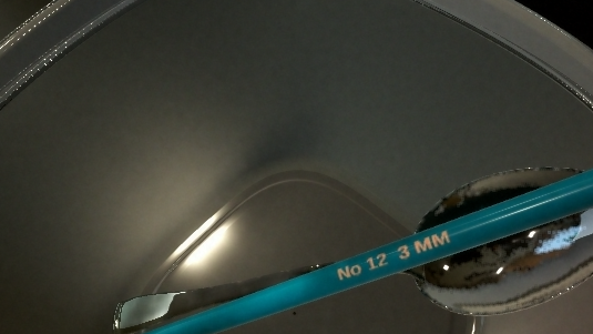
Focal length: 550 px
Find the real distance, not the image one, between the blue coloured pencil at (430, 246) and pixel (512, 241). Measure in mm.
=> 29 millimeters
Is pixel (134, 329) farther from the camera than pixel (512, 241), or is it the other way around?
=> Pixel (134, 329)
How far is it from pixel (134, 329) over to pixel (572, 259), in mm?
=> 136 millimeters
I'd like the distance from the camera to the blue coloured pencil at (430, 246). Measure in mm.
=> 125 millimeters
